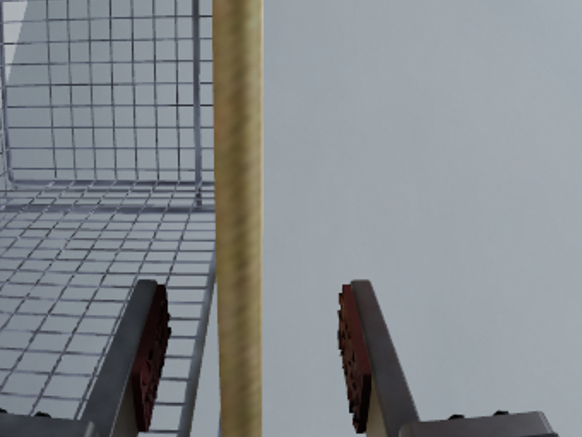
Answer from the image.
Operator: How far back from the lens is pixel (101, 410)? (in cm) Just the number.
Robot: 11.9
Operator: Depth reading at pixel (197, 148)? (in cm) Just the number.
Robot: 38.7
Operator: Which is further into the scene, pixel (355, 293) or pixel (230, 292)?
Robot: pixel (355, 293)
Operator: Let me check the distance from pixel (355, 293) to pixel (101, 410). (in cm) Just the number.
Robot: 7.0
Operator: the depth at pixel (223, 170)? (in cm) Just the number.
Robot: 12.7
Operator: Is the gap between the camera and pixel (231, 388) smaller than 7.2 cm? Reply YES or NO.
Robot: NO.
